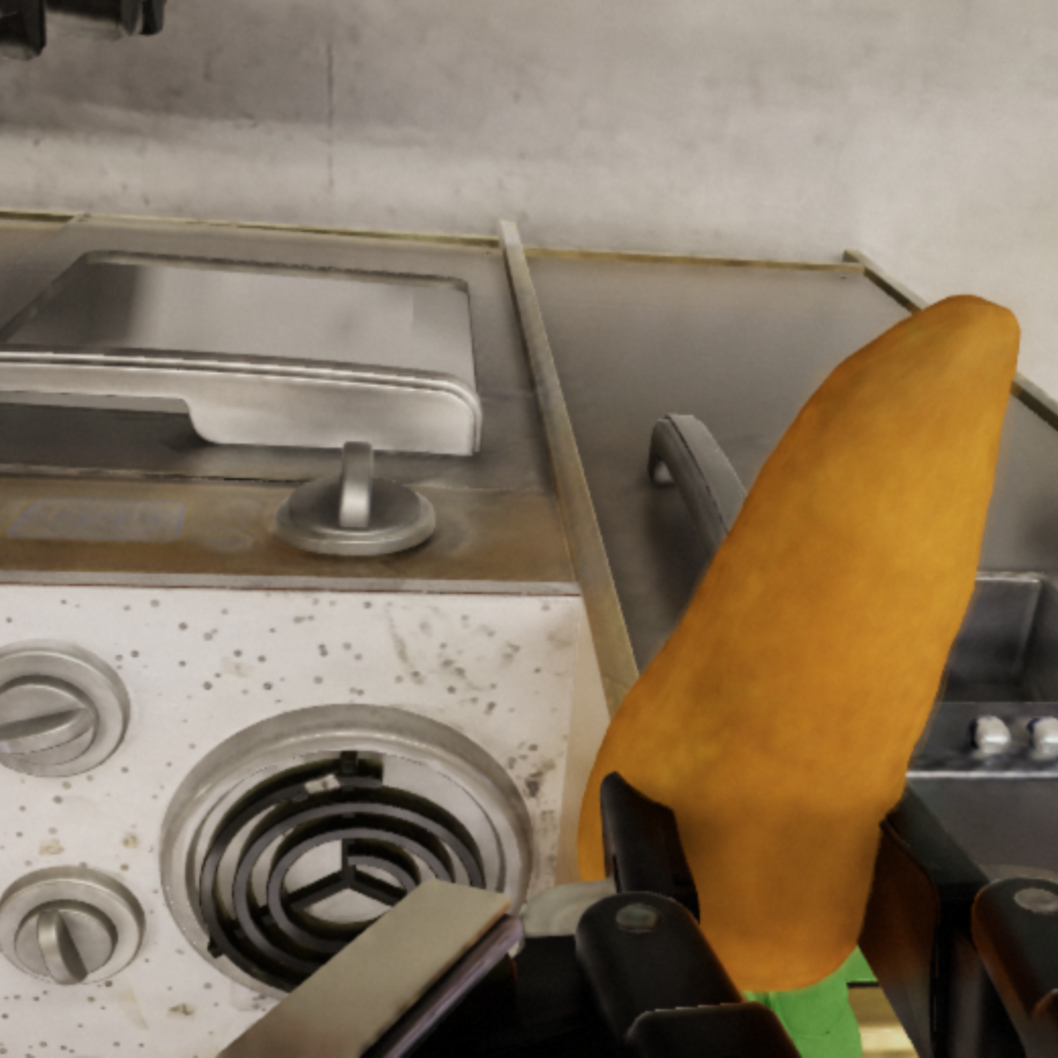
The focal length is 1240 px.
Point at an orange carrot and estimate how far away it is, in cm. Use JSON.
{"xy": [914, 475], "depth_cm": 11.7}
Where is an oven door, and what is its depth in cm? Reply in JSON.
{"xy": [76, 312], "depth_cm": 69.7}
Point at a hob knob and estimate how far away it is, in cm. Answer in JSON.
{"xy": [80, 934], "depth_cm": 44.6}
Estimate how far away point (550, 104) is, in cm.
90.7
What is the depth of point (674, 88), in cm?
91.1
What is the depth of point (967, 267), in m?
0.989
